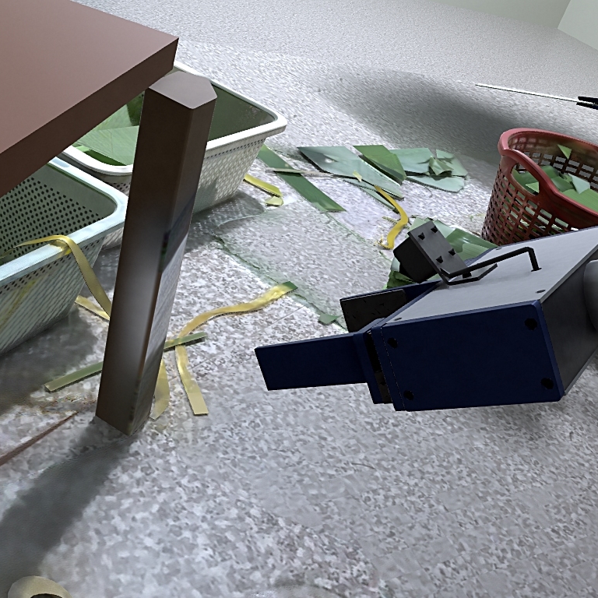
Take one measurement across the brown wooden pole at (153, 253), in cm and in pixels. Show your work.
True span ≈ 6.4 cm
Edge pixels: (120, 246), (182, 259)
Apparent span = √((182 - 120)² + (259 - 246)²) = 63 px
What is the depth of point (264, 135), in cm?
130.1
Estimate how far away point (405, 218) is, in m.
1.571
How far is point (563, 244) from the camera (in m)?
0.415
